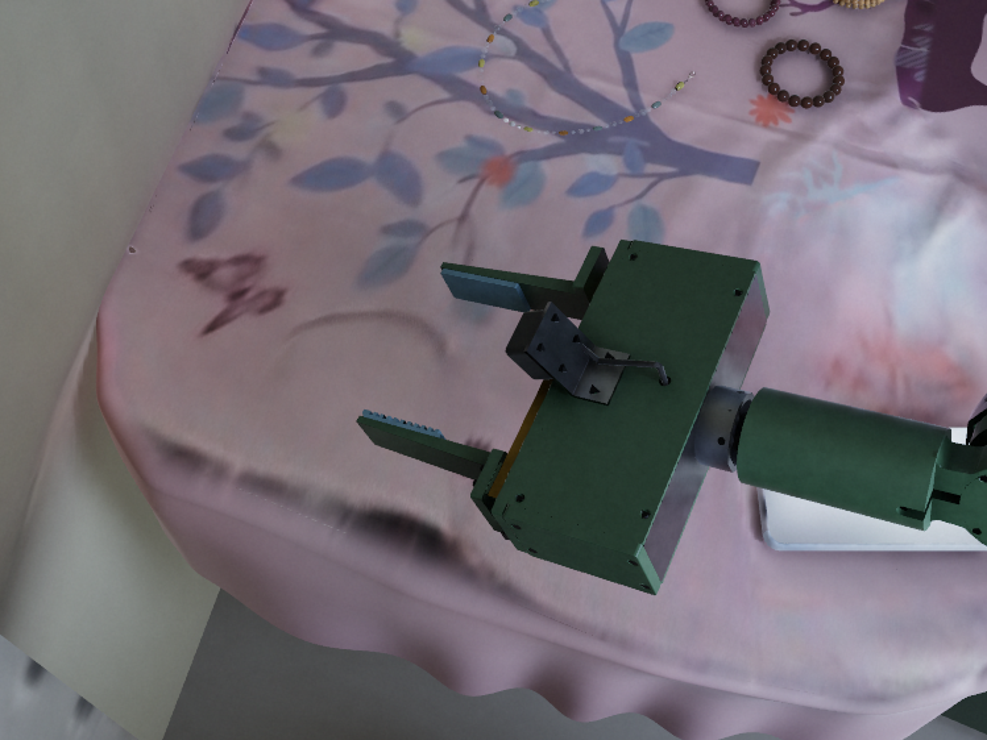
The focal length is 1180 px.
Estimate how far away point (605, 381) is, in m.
0.528
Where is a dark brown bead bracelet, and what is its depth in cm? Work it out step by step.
Position in the image: (807, 100)
Opposite edges: (760, 74), (843, 74)
Span in the image = 843 - 760 = 83 px
Physical span ≈ 6.1 cm
Distance from the camera = focal length * physical span / span in the image = 1180 * 6.1 / 83 = 86.7 cm
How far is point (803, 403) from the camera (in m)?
0.497
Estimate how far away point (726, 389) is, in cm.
51.9
